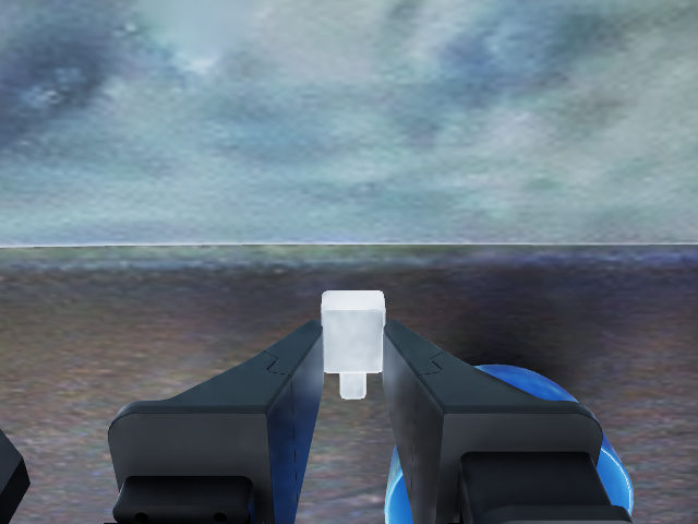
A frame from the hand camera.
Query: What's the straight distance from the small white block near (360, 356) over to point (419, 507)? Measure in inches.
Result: Roughly 2.0 inches.
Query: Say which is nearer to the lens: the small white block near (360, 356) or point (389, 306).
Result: The small white block near (360, 356).
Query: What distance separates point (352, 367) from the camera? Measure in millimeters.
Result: Roughly 189 millimeters.
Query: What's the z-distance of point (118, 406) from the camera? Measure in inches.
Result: Roughly 11.6 inches.
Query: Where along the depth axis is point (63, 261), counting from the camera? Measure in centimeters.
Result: Roughly 25.8 centimeters.
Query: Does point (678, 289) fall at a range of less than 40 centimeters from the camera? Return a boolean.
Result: True
